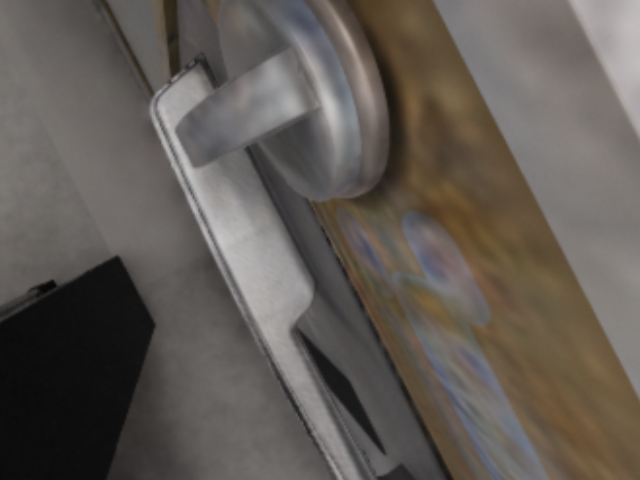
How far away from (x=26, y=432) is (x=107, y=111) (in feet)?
1.73

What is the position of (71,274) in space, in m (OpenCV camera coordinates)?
(-0.430, 0.063, 0.530)

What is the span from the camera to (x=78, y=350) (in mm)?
280

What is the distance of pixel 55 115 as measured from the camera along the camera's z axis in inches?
19.61

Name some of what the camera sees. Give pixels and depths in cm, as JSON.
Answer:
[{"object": "panel knob", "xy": [269, 26], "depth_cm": 6.1}]

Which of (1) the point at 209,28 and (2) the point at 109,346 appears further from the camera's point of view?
(2) the point at 109,346

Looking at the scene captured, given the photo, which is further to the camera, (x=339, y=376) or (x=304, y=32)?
(x=339, y=376)

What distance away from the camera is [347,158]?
7.1 cm

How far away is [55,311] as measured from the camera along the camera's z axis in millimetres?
266

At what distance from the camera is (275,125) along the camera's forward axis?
2.41 inches

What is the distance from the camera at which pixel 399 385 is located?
148 millimetres

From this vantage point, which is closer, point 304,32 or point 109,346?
point 304,32

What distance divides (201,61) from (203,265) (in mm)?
511

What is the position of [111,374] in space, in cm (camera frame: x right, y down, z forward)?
(-21.2, 13.6, 32.9)

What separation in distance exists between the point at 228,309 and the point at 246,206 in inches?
20.37

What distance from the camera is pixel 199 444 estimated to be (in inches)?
24.96

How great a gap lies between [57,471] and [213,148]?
0.25 meters

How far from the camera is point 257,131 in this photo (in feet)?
0.20
